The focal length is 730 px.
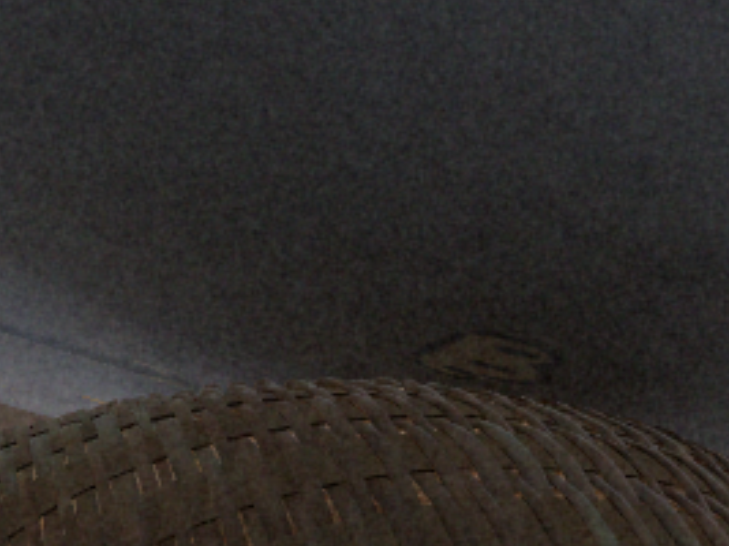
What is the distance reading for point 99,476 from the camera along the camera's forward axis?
10.1 cm

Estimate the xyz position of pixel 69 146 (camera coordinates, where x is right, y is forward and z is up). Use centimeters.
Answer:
(-5.7, 13.6, 2.4)

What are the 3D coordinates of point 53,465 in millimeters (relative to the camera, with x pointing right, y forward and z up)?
(-48, 106, -30)

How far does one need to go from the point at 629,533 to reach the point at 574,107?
0.057 metres

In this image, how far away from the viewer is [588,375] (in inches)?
7.68

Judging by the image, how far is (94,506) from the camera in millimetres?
97

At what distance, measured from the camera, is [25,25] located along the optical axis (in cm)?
10.2

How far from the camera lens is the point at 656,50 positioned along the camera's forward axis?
8.2 centimetres

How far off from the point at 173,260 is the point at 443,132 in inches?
4.12

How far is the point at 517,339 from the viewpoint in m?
0.182

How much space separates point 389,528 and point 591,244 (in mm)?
59

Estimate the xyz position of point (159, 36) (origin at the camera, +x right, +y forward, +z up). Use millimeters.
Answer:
(-28, 98, 31)

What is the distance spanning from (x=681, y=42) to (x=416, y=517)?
6.2 cm

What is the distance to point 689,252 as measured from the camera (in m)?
0.122

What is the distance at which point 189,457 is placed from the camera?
10.4cm

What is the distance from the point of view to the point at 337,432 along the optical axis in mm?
111
